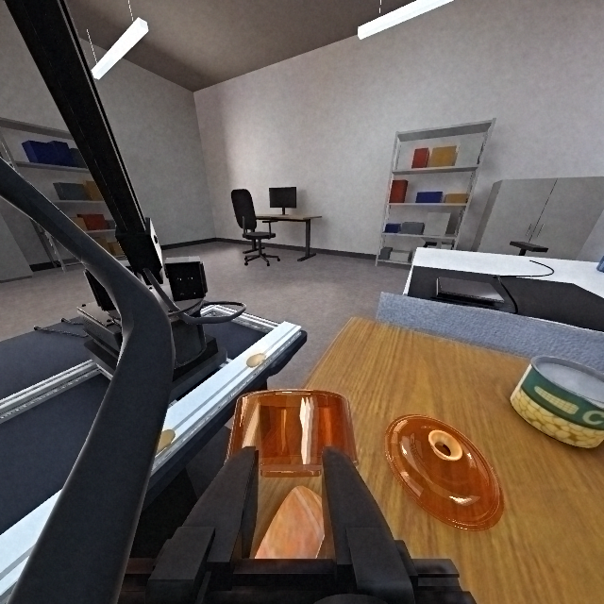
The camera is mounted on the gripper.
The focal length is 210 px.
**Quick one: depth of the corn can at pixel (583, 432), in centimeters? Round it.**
19 cm

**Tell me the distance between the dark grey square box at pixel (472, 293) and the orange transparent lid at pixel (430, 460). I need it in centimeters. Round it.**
42 cm

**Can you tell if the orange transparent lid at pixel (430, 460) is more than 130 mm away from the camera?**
yes

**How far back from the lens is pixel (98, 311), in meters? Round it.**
0.29 m

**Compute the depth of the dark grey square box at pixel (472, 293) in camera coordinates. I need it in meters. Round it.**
0.46 m

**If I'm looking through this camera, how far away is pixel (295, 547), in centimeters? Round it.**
12 cm

